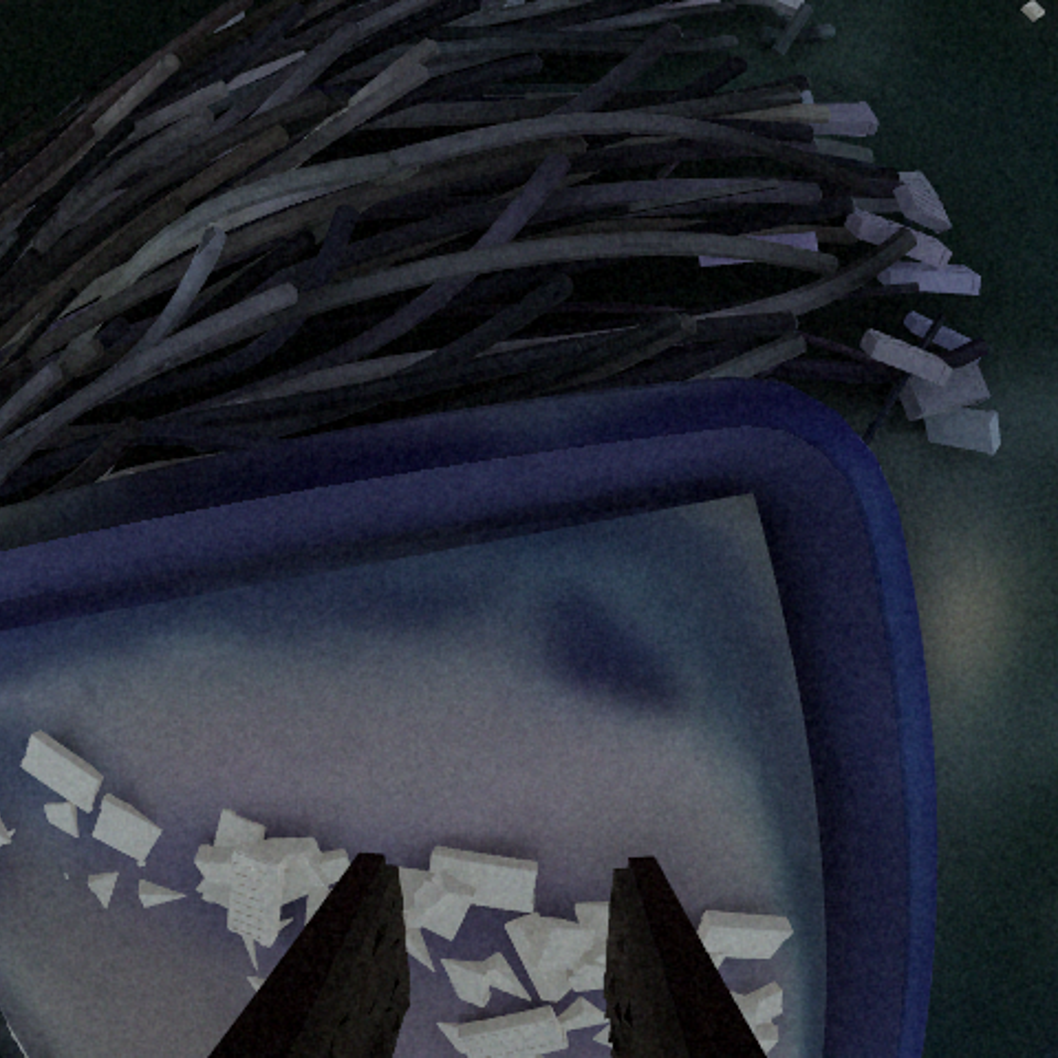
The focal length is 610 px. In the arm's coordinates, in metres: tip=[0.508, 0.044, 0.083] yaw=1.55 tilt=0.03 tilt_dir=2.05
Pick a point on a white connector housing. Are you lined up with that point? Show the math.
White connector housing: at (267, 882)
Spot straight below the gripper: (507, 824)
Error right in the image ≈ -0.043 m
Error up in the image ≈ -0.009 m
Image right, in the arm's axes = (cos(yaw), sin(yaw)) = (cos(1.55), sin(1.55)) = (0.021, 1.000)
Image up, in the arm's axes = (-sin(yaw), cos(yaw)) = (-1.000, 0.021)
Move = error right · image right + error up · image up = -0.043 · (0.021, 1.000) + (-0.009) · (-1.000, 0.021) = (0.008, -0.043) m
Goal = tip + move = (0.508, 0.044) + (0.008, -0.043) = (0.516, 0.001) m
Distance to move = √(0.008² + (-0.043)²) = 0.044 m
Lined up (within 0.02 m)? 0.044 ≥ 0.02, so no
